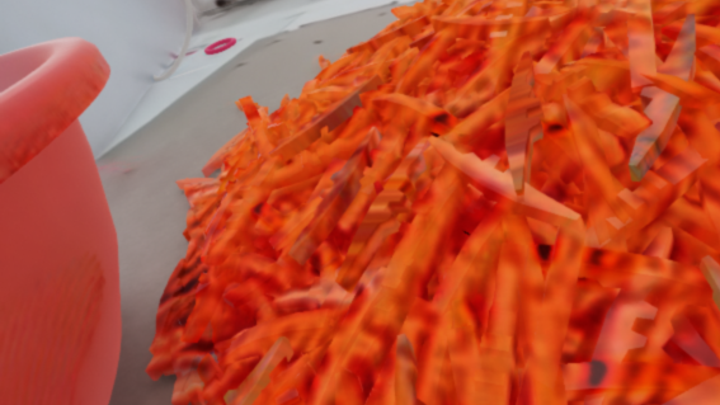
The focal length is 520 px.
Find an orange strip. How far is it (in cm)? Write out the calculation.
Position in the image: (344, 197)
Edges: (293, 258), (380, 133)
Size in pixels = √((380 − 293)² + (258 − 133)²) = 152 px
Physical size ≈ 4.8 cm
Depth = focal length × physical size / size in pixels = 520 × 4.8 / 152 = 16.4 cm
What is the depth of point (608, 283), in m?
0.107
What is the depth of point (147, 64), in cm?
57.7
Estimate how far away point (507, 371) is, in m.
0.097
